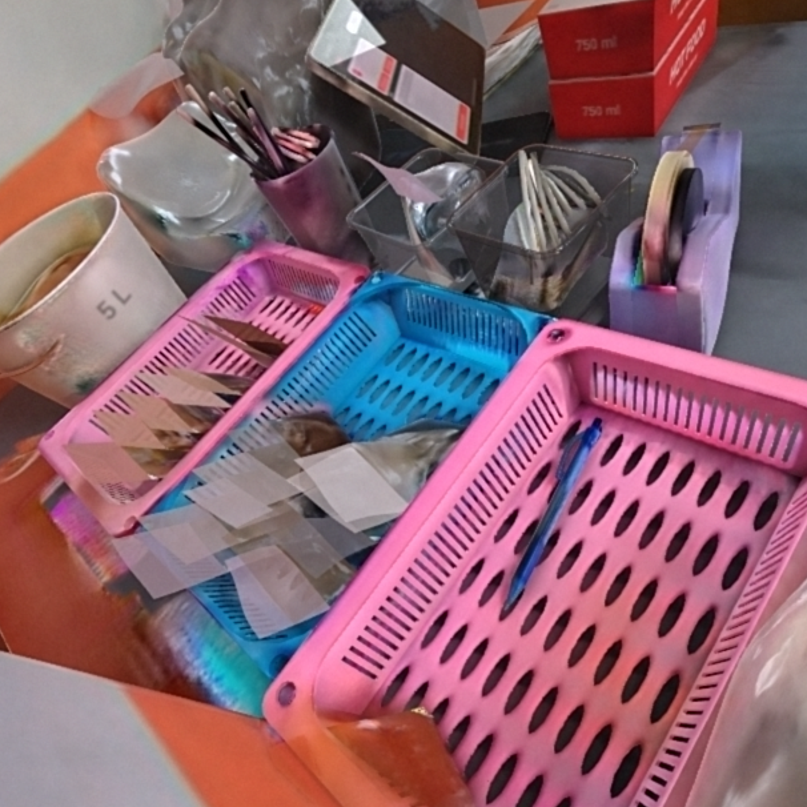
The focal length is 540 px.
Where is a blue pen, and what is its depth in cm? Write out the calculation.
Location: (551, 513)
Edge pixels: (507, 595), (589, 426)
Apparent size = sqrt((589 - 507)^2 + (595 - 426)^2) = 188 px
Actual size: about 12.6 cm
Depth = focal length * actual size / apparent size = 540 * 12.6 / 188 = 36.2 cm
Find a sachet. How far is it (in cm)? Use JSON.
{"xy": [389, 751], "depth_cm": 27.4}
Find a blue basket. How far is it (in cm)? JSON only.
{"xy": [385, 293], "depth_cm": 48.4}
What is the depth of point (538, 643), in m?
0.307
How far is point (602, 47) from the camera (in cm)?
50.3
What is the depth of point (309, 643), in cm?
29.7
